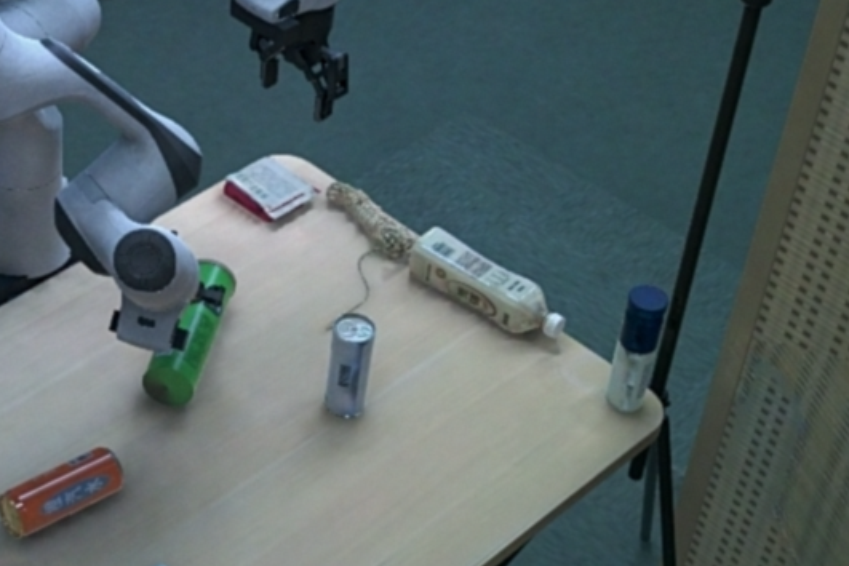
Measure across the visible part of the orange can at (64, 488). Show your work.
Physical size ~ 15.4 cm
Opposite edges: (1, 520), (119, 461)
Size in the image = sqrt((119 - 1)**2 + (520 - 461)**2) = 132 px
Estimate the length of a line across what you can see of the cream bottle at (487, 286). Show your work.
Physical size ~ 20.5 cm
Opposite edges: (413, 244), (546, 321)
Size in the image = sqrt((546 - 413)**2 + (321 - 244)**2) = 154 px
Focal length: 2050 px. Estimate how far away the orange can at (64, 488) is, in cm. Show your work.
Depth = focal length * physical size / size in the image = 2050 * 15.4 / 132 = 239.2 cm
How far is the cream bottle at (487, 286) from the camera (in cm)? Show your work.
Depth = focal length * physical size / size in the image = 2050 * 20.5 / 154 = 272.9 cm
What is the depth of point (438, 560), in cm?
238.5
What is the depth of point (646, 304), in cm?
248.7
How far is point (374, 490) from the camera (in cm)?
246.8
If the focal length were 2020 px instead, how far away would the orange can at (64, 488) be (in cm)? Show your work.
Depth = focal length * physical size / size in the image = 2020 * 15.4 / 132 = 235.7 cm
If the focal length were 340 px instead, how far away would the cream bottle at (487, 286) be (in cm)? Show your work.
Depth = focal length * physical size / size in the image = 340 * 20.5 / 154 = 45.3 cm
